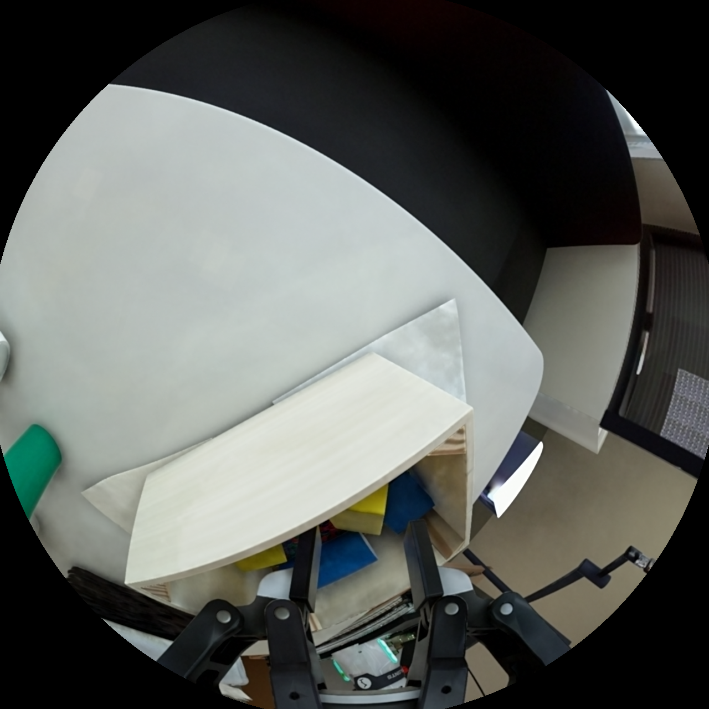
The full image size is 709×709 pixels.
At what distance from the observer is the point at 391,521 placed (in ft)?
0.419

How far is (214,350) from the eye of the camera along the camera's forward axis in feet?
0.296

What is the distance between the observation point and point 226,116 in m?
0.061

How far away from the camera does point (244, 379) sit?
99mm

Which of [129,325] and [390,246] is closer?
[129,325]

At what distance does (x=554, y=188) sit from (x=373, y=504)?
2.457ft

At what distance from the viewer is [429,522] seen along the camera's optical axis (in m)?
0.139

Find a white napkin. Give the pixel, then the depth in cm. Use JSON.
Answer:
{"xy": [426, 337], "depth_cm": 12.8}

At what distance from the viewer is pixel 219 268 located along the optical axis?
8.3 cm

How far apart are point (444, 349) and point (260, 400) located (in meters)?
0.101

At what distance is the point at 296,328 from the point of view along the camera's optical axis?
103 millimetres

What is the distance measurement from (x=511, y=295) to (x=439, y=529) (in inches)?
24.20

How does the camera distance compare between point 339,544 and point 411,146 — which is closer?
point 339,544

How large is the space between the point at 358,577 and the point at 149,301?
195 millimetres

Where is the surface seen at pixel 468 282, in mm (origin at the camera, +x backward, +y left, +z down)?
(-137, -69, -44)

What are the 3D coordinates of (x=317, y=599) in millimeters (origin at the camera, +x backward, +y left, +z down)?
(-112, 25, 166)

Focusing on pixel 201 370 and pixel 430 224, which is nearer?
pixel 201 370

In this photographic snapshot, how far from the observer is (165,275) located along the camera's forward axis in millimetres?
74
